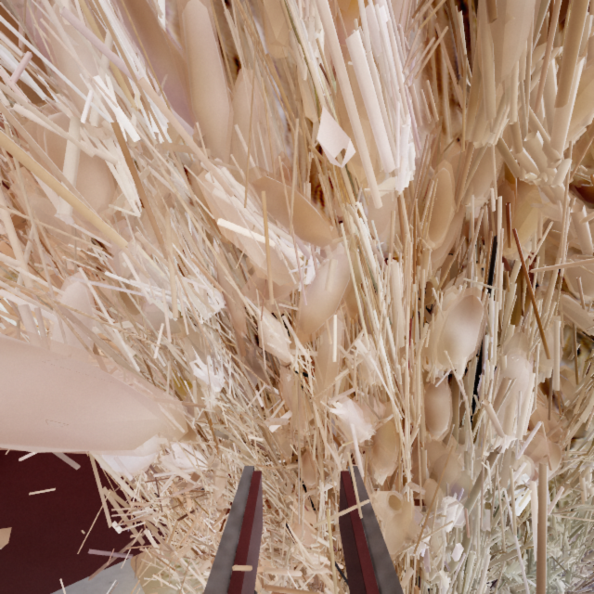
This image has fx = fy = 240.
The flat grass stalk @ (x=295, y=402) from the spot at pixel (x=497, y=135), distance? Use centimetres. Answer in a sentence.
The distance of the flat grass stalk @ (x=295, y=402) from the spot at pixel (x=497, y=135) is about 11.9cm.
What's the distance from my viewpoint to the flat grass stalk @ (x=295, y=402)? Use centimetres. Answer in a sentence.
In this image, the depth of the flat grass stalk @ (x=295, y=402) is roughly 11.2cm.
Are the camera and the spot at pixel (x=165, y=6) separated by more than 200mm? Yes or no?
No.
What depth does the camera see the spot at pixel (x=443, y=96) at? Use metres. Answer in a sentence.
The z-distance from the camera to the spot at pixel (x=443, y=96) is 0.134m.
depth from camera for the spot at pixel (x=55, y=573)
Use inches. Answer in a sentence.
The distance between the lens and the spot at pixel (x=55, y=573) is 15.9in.
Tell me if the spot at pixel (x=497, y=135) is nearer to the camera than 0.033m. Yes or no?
No.
